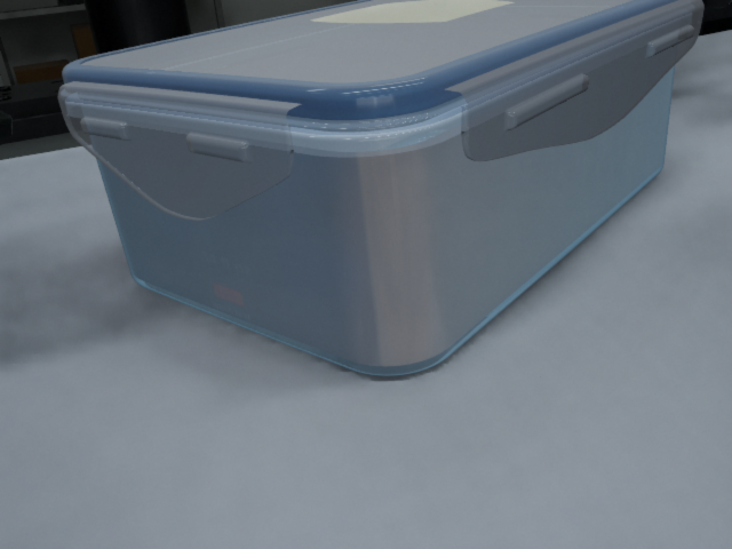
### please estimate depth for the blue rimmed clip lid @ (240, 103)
Its depth is about 13.6cm.

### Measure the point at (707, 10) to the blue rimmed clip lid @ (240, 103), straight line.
Approximately 60.0cm.

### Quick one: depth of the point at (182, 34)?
I'd say 44.5cm.

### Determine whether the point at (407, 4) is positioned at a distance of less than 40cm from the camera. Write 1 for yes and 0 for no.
1

